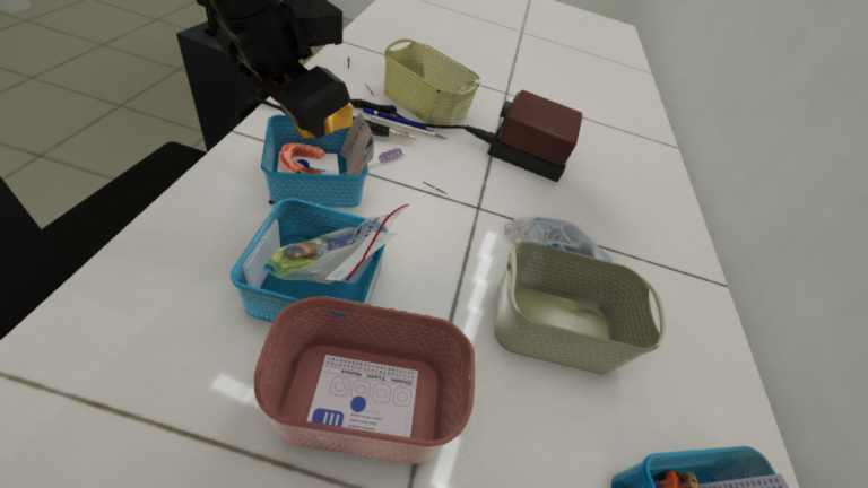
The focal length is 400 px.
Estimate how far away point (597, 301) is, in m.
0.59
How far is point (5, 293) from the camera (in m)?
0.61
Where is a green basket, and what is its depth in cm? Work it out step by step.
Pixel: (410, 83)
Endpoints: (385, 59), (468, 108)
Apparent span = √((468 - 385)² + (108 - 59)²) = 96 px
Real span ≈ 19.2 cm
Distance = focal length × real span / apparent span = 400 × 19.2 / 96 = 80.0 cm
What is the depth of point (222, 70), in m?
0.88
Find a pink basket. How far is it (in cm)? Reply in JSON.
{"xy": [444, 382], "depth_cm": 45.9}
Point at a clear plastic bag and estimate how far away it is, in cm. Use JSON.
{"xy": [347, 256], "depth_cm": 40.9}
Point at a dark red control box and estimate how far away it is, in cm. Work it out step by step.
Pixel: (526, 131)
Endpoints: (501, 121), (573, 149)
Apparent span = √((573 - 501)² + (149 - 121)²) = 77 px
Real span ≈ 14.1 cm
Distance = focal length × real span / apparent span = 400 × 14.1 / 77 = 73.2 cm
